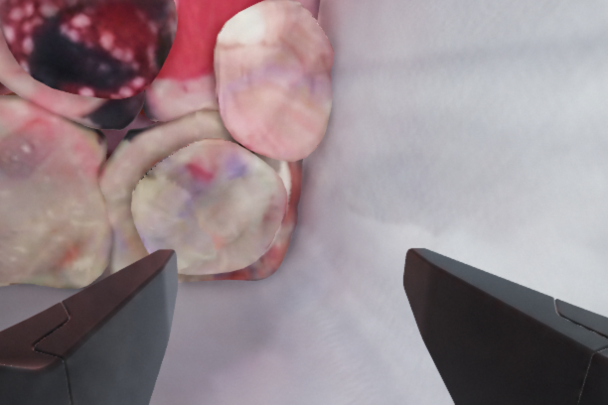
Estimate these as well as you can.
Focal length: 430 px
To point right at point [336, 32], I need to shift 5.6 cm right and 6.5 cm up.
Aligning the fingers with the pink cloth at pixel [268, 64], as seen in the wrist camera, takes a vertical move of 4.2 cm up.
Measured left/right from the fingertips, the beige cloth at pixel [214, 234] sits 3.9 cm left.
